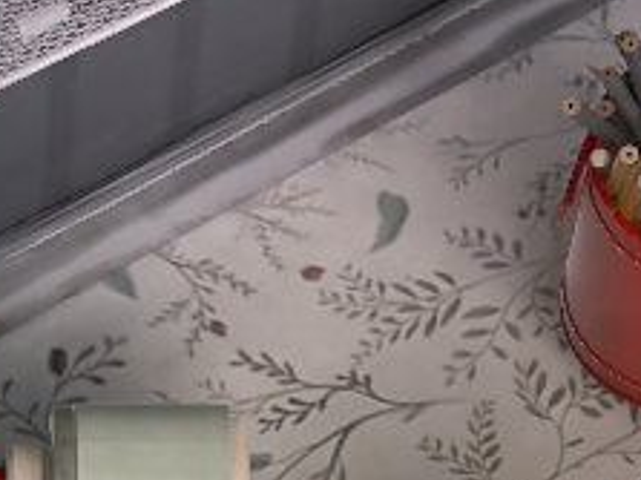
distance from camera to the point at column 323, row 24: 2.27 meters.
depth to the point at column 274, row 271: 2.22 meters.
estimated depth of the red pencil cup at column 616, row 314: 2.16 meters.
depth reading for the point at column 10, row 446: 2.09 meters.
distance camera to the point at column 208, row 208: 2.24 meters.
